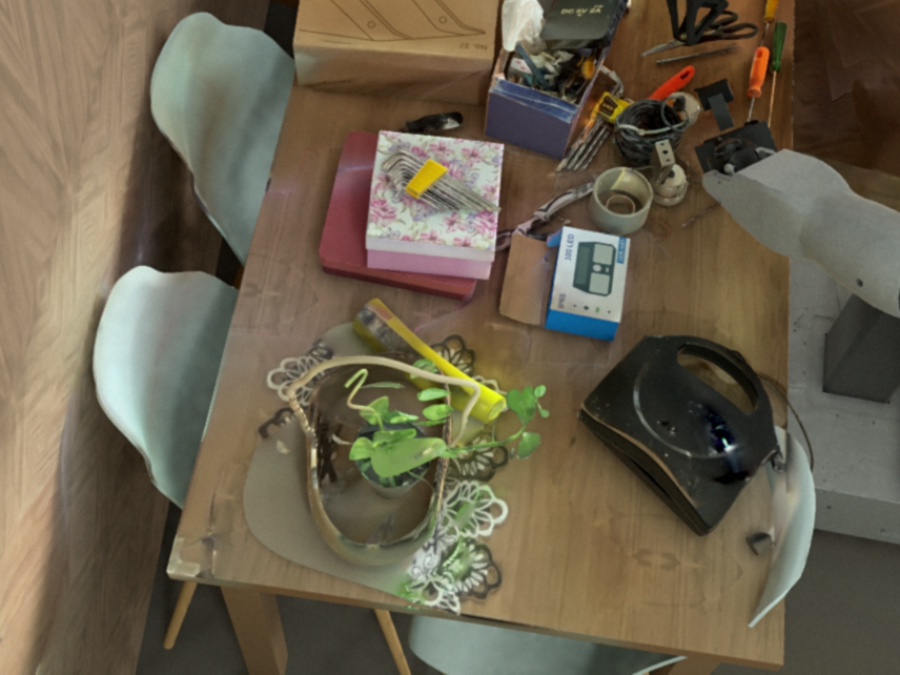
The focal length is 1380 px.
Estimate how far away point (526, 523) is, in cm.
182.4
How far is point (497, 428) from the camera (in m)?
1.890
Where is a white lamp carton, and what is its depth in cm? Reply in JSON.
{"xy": [596, 262], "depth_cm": 195.7}
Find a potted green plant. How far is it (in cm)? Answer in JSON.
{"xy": [388, 443], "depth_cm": 165.2}
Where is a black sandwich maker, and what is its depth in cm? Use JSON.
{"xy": [662, 432], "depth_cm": 180.6}
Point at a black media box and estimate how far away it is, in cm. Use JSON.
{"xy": [597, 20], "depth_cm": 209.8}
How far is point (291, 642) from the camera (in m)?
2.479
